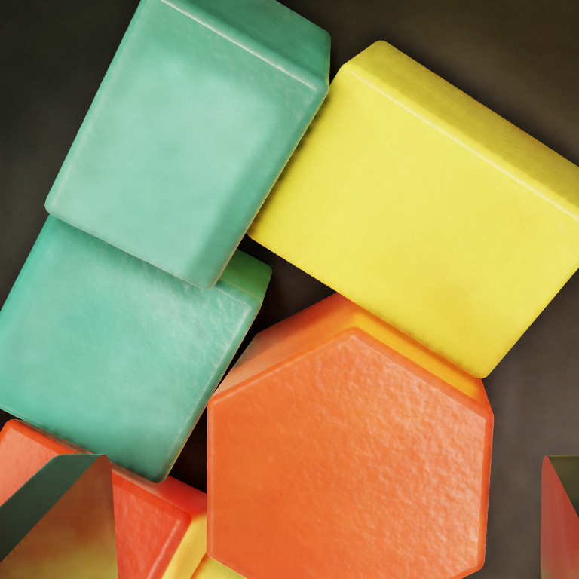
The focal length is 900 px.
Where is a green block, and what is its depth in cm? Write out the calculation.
Position in the image: (237, 87)
Edges: (104, 78), (284, 167)
Span in pixels = √((284 − 104)² + (167 − 78)²) = 201 px
Real span ≈ 2.3 cm
Distance from the camera = focal length × real span ÷ span in pixels = 900 × 2.3 ÷ 201 = 10.3 cm
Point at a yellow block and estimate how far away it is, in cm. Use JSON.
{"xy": [464, 207], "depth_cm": 11.7}
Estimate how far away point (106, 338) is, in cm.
12.5
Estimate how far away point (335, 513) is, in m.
0.117
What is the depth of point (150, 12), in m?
0.102
